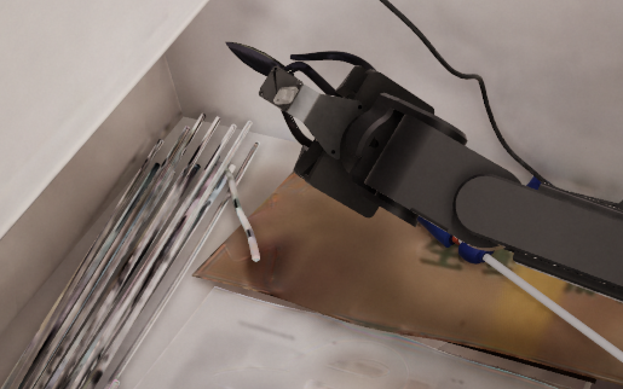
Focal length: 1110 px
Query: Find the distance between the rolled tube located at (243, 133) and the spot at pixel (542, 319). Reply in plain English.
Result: I'd say 399 mm.
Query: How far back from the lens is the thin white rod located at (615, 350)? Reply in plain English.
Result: 890 mm.
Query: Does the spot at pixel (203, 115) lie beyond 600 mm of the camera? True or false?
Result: True.
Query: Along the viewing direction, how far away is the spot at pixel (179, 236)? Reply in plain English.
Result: Estimated at 1087 mm.
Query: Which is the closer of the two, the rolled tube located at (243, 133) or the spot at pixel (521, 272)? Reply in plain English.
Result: The spot at pixel (521, 272) is the nearer one.
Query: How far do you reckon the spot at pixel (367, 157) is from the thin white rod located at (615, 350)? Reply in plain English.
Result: That's roughly 265 mm.
